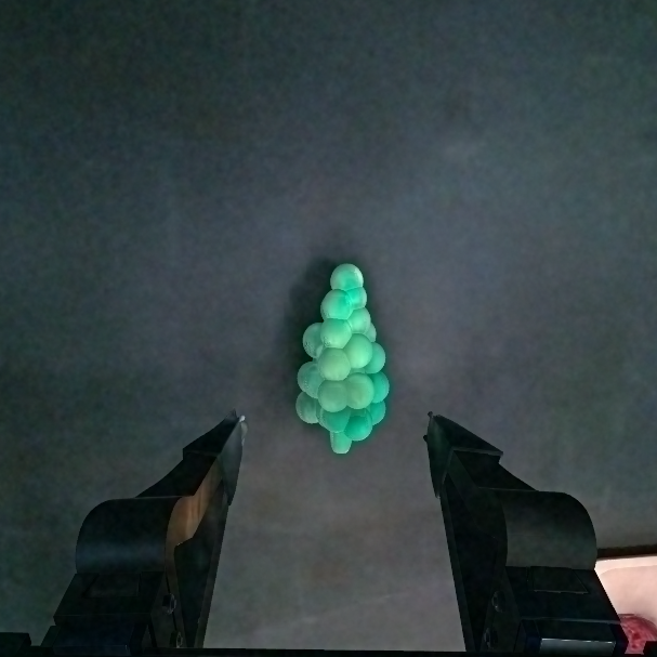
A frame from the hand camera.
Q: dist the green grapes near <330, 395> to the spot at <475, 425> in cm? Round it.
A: approx. 10 cm
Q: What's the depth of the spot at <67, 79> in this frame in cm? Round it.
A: approx. 21 cm
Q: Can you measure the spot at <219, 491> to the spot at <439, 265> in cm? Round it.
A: approx. 14 cm
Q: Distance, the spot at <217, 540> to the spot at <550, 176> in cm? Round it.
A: approx. 20 cm
